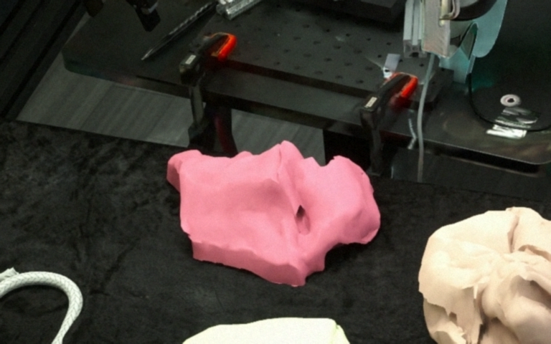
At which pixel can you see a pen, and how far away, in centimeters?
[163,41], 254.3 centimeters

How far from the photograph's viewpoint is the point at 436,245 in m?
2.189

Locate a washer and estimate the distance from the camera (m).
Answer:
(516,100), 2.413 m

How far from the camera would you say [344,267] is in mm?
2264

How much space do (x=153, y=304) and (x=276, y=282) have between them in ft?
0.419

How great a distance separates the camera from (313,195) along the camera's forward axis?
2255 mm

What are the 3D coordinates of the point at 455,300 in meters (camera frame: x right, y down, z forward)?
(0.173, 0.123, 2.123)

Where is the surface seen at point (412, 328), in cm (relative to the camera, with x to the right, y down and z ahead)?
(13.5, 15.5, 218.7)

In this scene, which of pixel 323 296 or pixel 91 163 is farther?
pixel 91 163

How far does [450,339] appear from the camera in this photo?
6.970ft

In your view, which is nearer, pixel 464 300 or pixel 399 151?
pixel 464 300

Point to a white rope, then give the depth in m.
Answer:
(10, 279), 2.274 m

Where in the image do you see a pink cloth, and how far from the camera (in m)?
(251, 219), 2.261 m

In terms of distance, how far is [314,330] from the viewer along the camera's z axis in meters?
2.136

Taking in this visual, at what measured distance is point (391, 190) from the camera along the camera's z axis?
2.353 meters

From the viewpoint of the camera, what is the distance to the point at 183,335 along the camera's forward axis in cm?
220.9

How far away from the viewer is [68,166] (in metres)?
2.430

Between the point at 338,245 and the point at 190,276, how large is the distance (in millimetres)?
156

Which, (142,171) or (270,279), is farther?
(142,171)

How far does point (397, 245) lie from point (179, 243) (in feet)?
0.750
